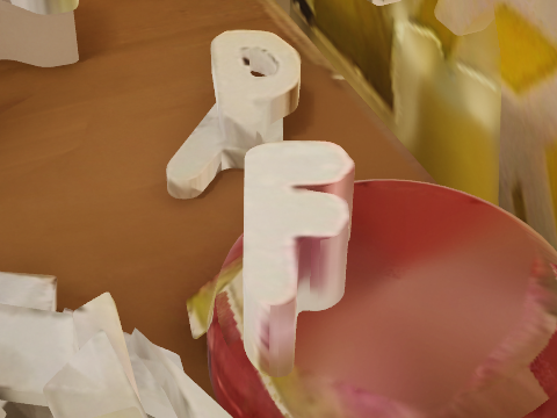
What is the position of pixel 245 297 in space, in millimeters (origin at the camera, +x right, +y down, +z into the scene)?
(-8, 21, 279)

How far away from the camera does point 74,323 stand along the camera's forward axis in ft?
0.99

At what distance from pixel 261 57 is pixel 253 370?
157mm

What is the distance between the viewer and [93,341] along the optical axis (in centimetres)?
29.1

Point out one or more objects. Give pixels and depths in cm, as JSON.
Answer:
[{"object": "white angular scrap", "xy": [170, 376], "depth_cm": 28.9}]

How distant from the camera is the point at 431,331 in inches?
11.73

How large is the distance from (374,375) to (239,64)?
15.8 cm

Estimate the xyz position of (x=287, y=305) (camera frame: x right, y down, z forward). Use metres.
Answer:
(0.002, 0.022, 0.271)

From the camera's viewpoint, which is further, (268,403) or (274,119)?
(274,119)

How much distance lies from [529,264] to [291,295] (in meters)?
0.08

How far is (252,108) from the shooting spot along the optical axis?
39.4 centimetres

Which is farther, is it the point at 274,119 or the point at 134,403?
the point at 274,119

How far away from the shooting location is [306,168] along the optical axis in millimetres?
307

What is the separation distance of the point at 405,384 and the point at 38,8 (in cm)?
21.5

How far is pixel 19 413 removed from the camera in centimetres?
29.4

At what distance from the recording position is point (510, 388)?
0.29m

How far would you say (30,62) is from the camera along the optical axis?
442mm

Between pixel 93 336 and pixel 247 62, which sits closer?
pixel 93 336
